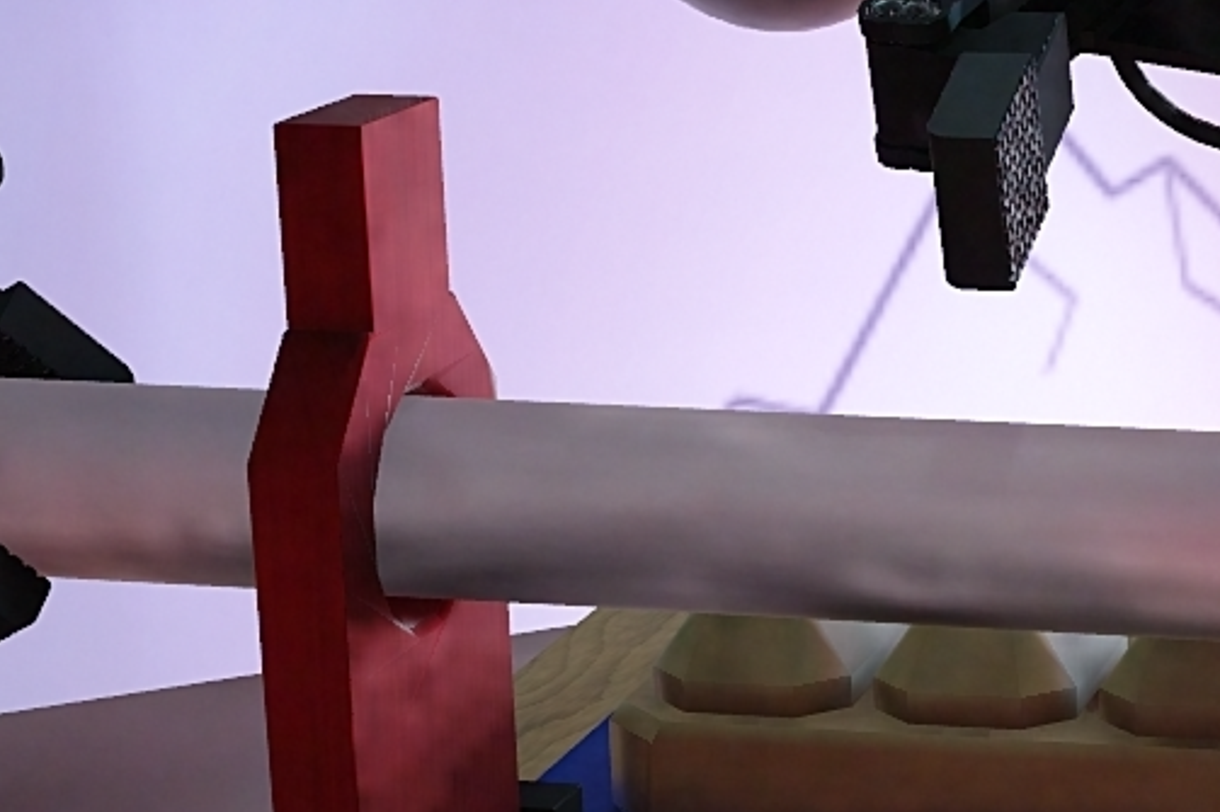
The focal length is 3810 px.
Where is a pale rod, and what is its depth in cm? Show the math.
Location: (990, 532)
Edge pixels: (900, 622), (911, 417)
Size in the image = √((911 - 900)² + (622 - 417)²) = 205 px
Real size ≈ 2.2 cm
Depth = focal length × real size / size in the image = 3810 × 2.2 / 205 = 40.9 cm
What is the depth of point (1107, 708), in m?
0.488
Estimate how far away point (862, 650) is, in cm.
50.3
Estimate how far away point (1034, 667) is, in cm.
48.8
